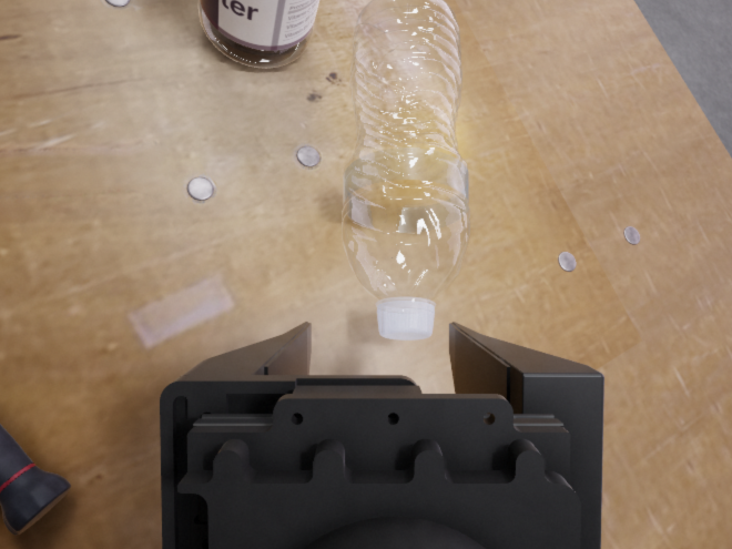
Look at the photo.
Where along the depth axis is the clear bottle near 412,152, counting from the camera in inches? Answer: 8.8
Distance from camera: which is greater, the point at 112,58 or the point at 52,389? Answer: point at 112,58
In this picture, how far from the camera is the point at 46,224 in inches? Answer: 9.0
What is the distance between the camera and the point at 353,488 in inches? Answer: 3.8
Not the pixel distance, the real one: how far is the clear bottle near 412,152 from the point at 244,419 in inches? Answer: 6.1
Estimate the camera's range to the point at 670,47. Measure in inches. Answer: 64.3
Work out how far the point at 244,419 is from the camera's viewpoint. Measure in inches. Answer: 4.2
